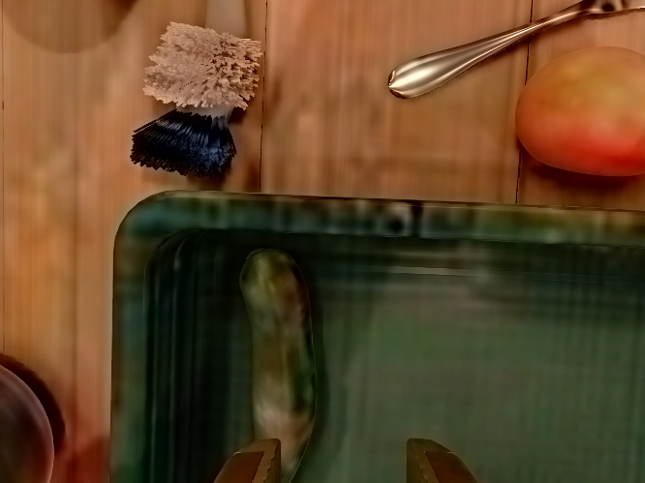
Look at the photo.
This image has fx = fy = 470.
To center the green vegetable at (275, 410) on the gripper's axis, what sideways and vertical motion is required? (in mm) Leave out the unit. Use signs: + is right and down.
-34, 19

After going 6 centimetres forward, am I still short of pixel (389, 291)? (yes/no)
yes

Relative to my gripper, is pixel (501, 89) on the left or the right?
right

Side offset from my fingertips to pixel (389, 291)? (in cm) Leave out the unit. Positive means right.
2.9

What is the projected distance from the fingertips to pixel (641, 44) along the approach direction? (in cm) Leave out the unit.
11.3

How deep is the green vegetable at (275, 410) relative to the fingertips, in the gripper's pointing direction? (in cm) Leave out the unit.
7.5

